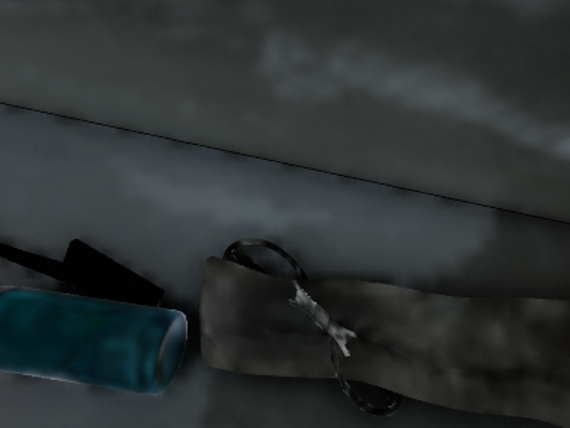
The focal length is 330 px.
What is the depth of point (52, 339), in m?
0.100
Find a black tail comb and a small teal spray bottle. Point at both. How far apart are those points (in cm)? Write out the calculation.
Black tail comb: at (129, 286), depth: about 12.5 cm
Small teal spray bottle: at (28, 329), depth: about 10.0 cm
Difference in the image plane: about 1.9 cm
Depth difference = 12.5 - 10.0 = 2.5 cm
Distance = sqrt(difference in the image plane^2 + depth difference^2) = sqrt(1.9^2 + 2.5^2) = 3.1 cm
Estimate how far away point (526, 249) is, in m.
0.131
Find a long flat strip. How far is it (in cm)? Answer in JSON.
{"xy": [547, 351], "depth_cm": 10.7}
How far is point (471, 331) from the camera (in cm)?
10.6
